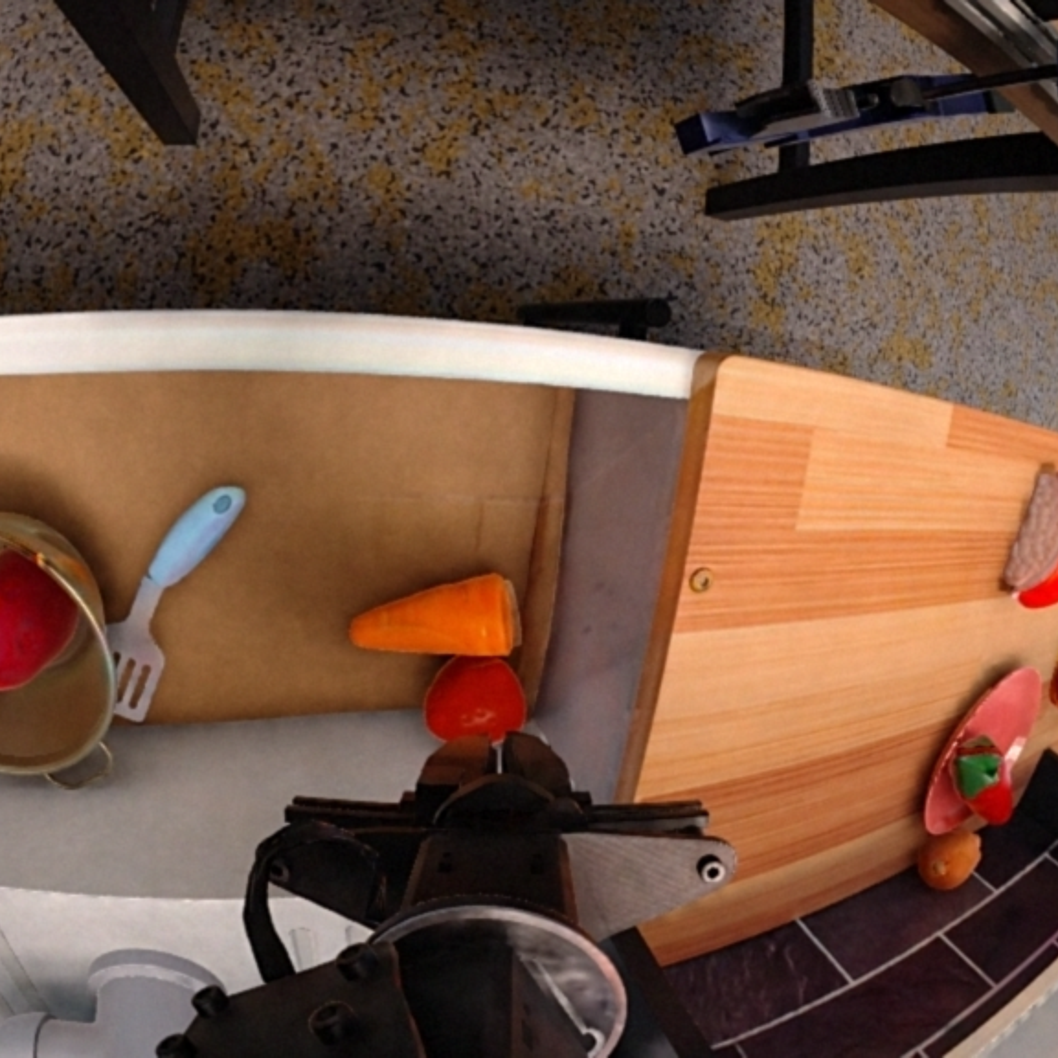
Prompt: The orange carrot at pixel (478, 627) — how wide is it in reality?
1: 4.6 cm
2: 2.4 cm
Response: 2

Prompt: The length of the orange carrot at pixel (478, 627) is what?
1: 5.9 cm
2: 2.4 cm
3: 3.8 cm
4: 9.2 cm
Response: 1

Prompt: Between the orange carrot at pixel (478, 627) and the metal pot at pixel (15, 741), how far is it?
1: 34.4 cm
2: 17.8 cm
3: 9.2 cm
4: 4.8 cm
Response: 2

